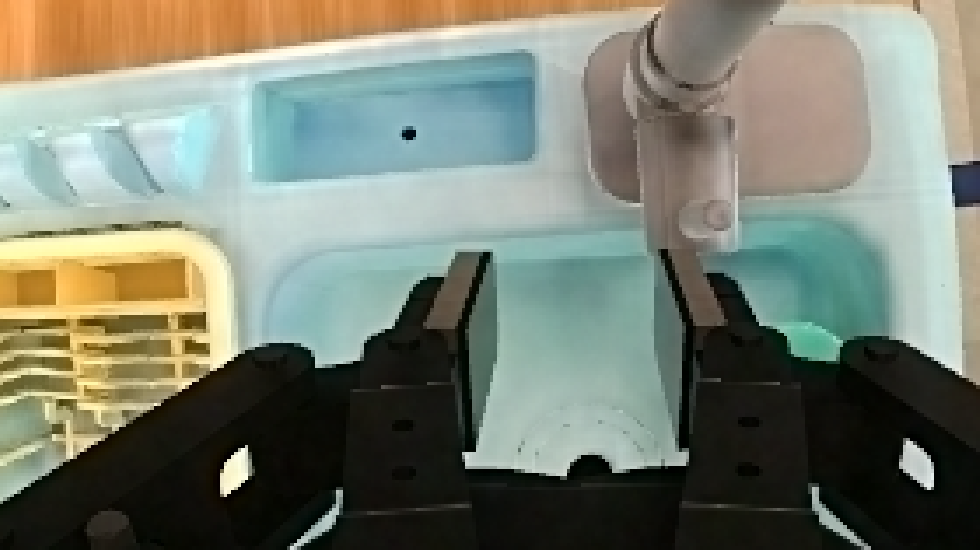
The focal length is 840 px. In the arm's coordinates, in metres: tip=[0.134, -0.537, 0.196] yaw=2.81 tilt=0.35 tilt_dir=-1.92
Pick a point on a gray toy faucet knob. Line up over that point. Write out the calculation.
Gray toy faucet knob: pixel (691, 218)
Where the gripper would land: (574, 277)
Gap right in the image ≈ 0.027 m
Gap up in the image ≈ 0.018 m
Image right, in the arm's axes = (cos(yaw), sin(yaw)) = (cos(2.81), sin(2.81)) = (-0.946, 0.326)
Image up, in the arm's axes = (-sin(yaw), cos(yaw)) = (-0.326, -0.946)
Move = gap right × image right + gap up × image up = 0.027 × (-0.946, 0.326) + 0.018 × (-0.326, -0.946) = (-0.031, -0.008) m
Goal = tip + move = (0.134, -0.537) + (-0.031, -0.008) = (0.103, -0.545) m
Length of the move = √((-0.031)² + (-0.008)²) = 0.032 m
Lined up to begin with (within 0.02 m)? 0.032 ≥ 0.02, so no
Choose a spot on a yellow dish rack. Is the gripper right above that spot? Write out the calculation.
Yellow dish rack: pixel (141, 282)
Where the gripper would land: (574, 277)
Gap right in the image ≈ -0.165 m
Gap up in the image ≈ -0.001 m
Image right, in the arm's axes = (cos(yaw), sin(yaw)) = (cos(2.81), sin(2.81)) = (-0.946, 0.326)
Image up, in the arm's axes = (-sin(yaw), cos(yaw)) = (-0.326, -0.946)
Move = gap right × image right + gap up × image up = -0.165 × (-0.946, 0.326) + (-0.001) × (-0.326, -0.946) = (0.156, -0.053) m
Goal = tip + move = (0.134, -0.537) + (0.156, -0.053) = (0.290, -0.590) m
Length of the move = √(0.156² + (-0.053)²) = 0.165 m
Lined up (within 0.02 m)? 0.165 ≥ 0.02, so no
